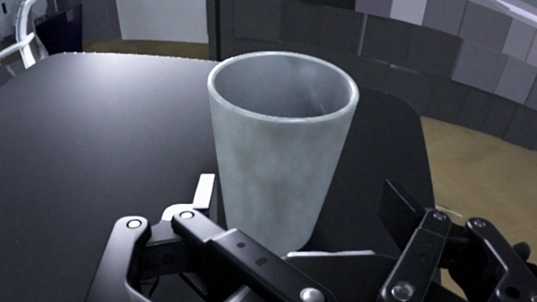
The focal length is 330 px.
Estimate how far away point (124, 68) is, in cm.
48.0
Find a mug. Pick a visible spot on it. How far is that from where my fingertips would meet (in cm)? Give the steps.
Where the fingertips would meet: at (297, 182), depth ≈ 17.4 cm
Mug: at (277, 185), depth ≈ 17.7 cm
Forward = object depth − fingertip depth = 17.7 − 17.4 = 0.3 cm
Right of the fingertips ≈ -1.0 cm
Down from the fingertips ≈ 0.1 cm
Total distance = √(forward² + right² + down²) = √(0.3² + (-1.0)² + 0.1²) = 1.0 cm
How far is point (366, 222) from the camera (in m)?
0.263
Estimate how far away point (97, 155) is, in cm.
32.6
